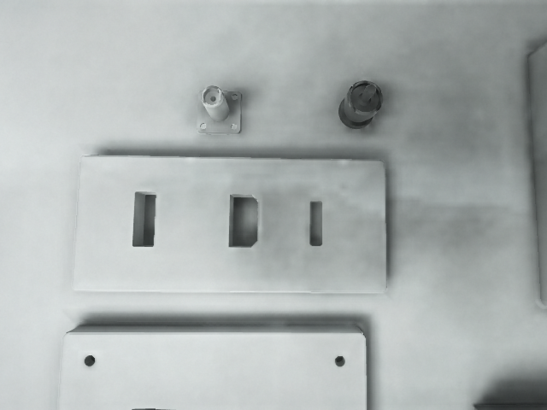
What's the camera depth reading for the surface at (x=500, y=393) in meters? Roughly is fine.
Approx. 0.12 metres

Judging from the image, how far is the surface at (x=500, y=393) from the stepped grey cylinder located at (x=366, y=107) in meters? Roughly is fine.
Approx. 0.12 metres

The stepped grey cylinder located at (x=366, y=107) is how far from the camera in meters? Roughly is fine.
Approx. 0.12 metres

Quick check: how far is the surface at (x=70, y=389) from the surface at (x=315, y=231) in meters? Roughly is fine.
Approx. 0.11 metres

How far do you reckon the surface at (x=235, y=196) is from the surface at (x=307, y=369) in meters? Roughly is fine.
Approx. 0.07 metres

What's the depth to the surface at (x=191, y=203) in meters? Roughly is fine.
Approx. 0.12 metres

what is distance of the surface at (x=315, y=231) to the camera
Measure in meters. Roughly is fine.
Approx. 0.13 metres

